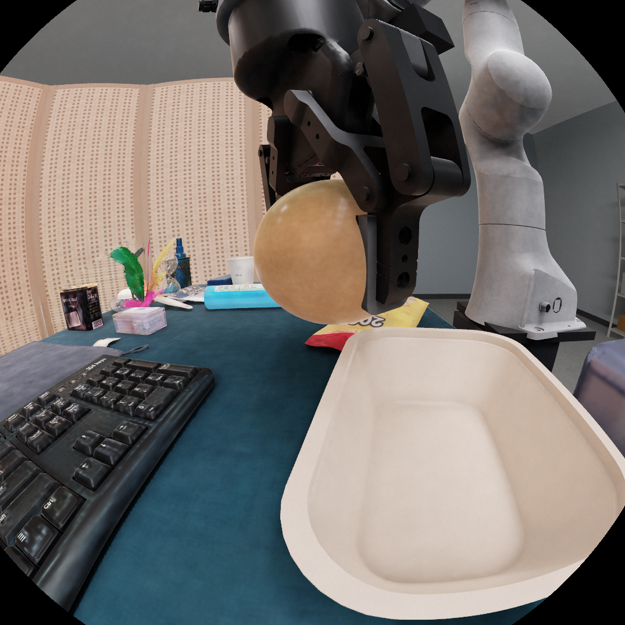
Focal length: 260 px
Prompt: how far away is the clear box at (128,320) from the camera in this shot
(Unit: mm) Tell me briefly.
Response: 336 mm.

Prompt: how far away is the colourful feather toy at (131,265) from the camera in this shot
(Unit: mm) Tell me briefly.
Response: 416 mm.

Prompt: how far away is the round orange-brown fruit at (292,260) from the camera in this shot
(Unit: mm) Tell me briefly.
Response: 91 mm.

Prompt: how far away is the beige food container at (435,469) from the camera in this shot
(Unit: mm) Tell me briefly.
Response: 115 mm.

Prompt: how far away is the spot at pixel (305,103) from the camera in this shot
(Unit: mm) Tell me briefly.
Response: 78 mm.

Prompt: how far away is the spot at pixel (336,129) from the camera in this shot
(Unit: mm) Tell me briefly.
Response: 76 mm.

